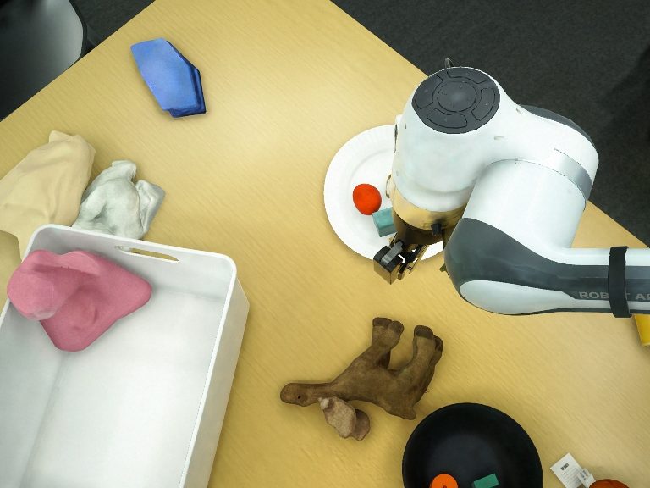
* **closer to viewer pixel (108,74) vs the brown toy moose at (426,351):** The brown toy moose at (426,351)
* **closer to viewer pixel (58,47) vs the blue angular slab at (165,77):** The blue angular slab at (165,77)
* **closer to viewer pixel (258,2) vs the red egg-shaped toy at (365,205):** The red egg-shaped toy at (365,205)
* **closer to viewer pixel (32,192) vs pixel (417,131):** Pixel (417,131)
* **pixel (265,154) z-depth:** 115.1 cm
